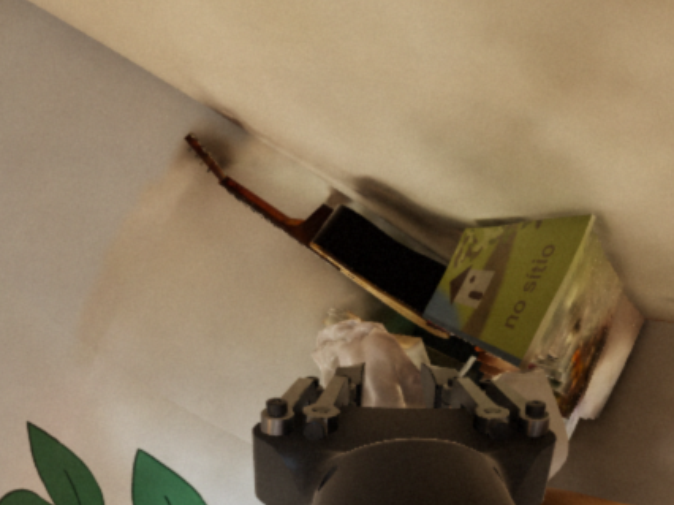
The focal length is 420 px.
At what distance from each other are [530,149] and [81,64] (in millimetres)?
780

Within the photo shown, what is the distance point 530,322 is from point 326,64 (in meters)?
0.27

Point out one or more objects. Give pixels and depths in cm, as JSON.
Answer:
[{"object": "small guitar", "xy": [372, 261], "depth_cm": 53.4}]

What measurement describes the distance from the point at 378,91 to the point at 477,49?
0.406ft

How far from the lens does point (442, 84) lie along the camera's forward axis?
10.60 inches

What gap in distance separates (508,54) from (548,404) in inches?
8.77

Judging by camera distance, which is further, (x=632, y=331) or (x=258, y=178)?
(x=258, y=178)

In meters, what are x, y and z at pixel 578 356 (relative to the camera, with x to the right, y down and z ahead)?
(0.226, 0.100, 0.338)

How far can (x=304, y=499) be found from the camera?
0.10 m

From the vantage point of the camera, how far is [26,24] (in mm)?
604

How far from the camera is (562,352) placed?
321 mm

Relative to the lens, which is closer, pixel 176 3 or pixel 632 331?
pixel 176 3

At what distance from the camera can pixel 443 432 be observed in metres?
0.12

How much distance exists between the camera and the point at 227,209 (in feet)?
2.26

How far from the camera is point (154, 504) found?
657 millimetres

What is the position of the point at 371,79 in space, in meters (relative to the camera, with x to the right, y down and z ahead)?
(0.027, -0.141, 0.318)

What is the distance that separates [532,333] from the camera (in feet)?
0.94

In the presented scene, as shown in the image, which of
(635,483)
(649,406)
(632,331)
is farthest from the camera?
(632,331)
